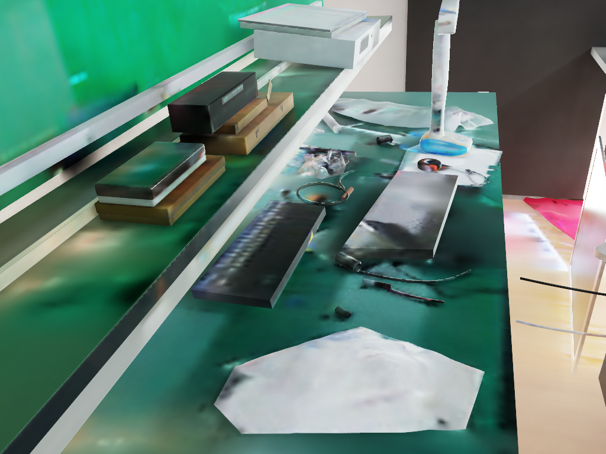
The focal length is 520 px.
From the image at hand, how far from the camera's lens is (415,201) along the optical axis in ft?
3.858

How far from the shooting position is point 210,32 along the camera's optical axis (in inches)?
46.06

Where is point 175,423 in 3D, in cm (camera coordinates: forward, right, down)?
(72.6, -17.8, 27.5)

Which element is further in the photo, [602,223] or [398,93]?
[398,93]

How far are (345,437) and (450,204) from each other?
0.670 meters

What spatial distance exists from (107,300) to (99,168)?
13.31 inches

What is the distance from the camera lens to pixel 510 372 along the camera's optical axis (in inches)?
29.93

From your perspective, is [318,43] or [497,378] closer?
[497,378]

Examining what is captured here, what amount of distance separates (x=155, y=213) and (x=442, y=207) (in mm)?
743

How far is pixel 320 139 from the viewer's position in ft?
5.377

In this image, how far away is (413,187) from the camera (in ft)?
4.055

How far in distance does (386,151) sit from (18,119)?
3.405 ft

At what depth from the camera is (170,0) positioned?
3.286 ft

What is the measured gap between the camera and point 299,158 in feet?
4.970

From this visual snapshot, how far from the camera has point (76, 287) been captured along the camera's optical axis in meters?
0.488

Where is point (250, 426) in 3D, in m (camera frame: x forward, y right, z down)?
(0.706, -0.072, 0.271)

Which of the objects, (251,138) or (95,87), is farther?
(95,87)
